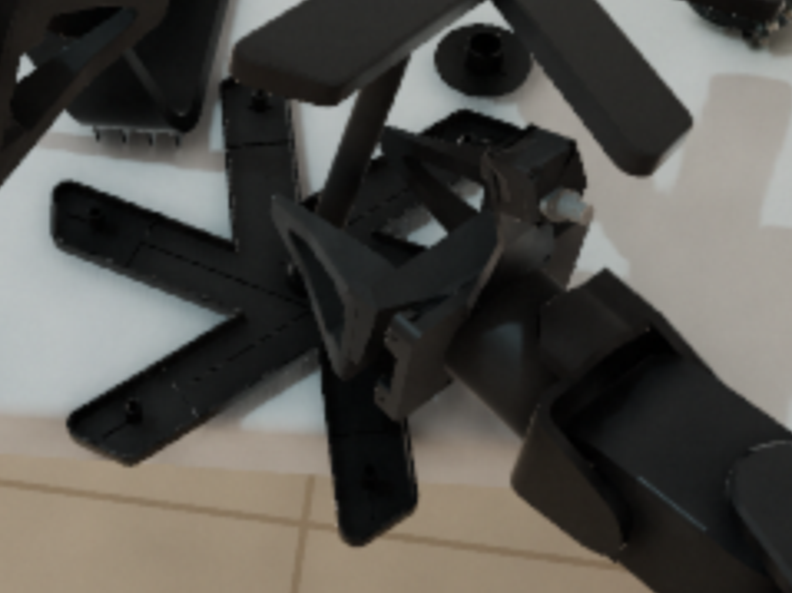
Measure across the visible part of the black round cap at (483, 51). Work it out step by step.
Physical size ≈ 4.0 cm
Endpoints: (483, 23), (483, 99)
Apparent size = 99 - 23 = 76 px
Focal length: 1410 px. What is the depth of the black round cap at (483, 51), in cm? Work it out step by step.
Distance = focal length * physical size / apparent size = 1410 * 4.0 / 76 = 74.2 cm
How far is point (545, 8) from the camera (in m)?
0.490
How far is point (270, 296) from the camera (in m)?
0.658
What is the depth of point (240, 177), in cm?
69.8
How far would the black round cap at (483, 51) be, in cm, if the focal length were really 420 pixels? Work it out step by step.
Distance = focal length * physical size / apparent size = 420 * 4.0 / 76 = 22.1 cm
